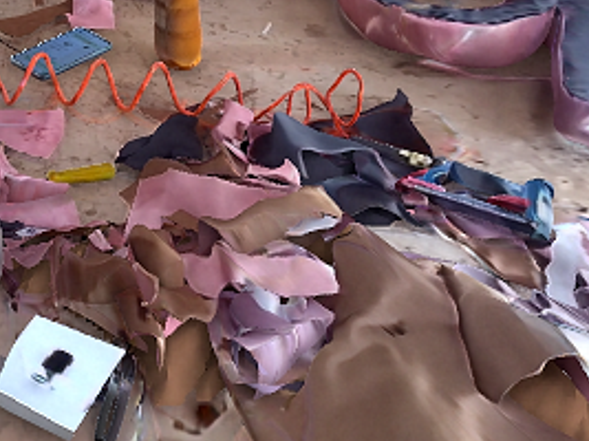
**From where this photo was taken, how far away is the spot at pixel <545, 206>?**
163 cm, roughly.

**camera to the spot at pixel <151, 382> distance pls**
Depth: 129 cm.

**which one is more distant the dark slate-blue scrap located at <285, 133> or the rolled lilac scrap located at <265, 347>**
That's the dark slate-blue scrap.

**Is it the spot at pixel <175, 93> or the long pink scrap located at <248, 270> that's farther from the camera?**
The spot at pixel <175, 93> sits farther back.

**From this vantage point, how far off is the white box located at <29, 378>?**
I'd estimate 120 cm.

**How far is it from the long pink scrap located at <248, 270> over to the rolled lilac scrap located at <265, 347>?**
14 cm or so.

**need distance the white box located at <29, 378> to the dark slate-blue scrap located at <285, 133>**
Estimated: 58 cm.

